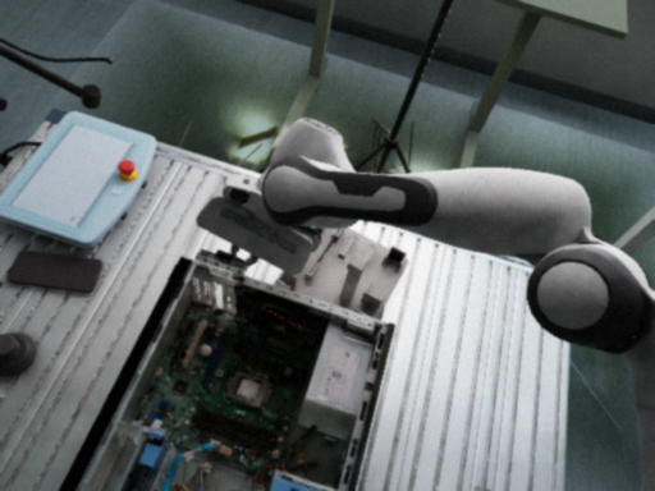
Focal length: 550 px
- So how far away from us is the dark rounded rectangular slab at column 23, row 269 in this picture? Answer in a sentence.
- That's 101.7 cm.
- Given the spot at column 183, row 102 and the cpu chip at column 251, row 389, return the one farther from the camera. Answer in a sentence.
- The spot at column 183, row 102 is deeper.
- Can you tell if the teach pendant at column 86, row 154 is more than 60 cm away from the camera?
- yes
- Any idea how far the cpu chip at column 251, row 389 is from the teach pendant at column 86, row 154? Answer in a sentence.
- It's about 59.1 cm.
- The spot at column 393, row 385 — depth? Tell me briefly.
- 100.6 cm, roughly.
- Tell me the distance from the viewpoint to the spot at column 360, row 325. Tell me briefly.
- Looks like 86.9 cm.
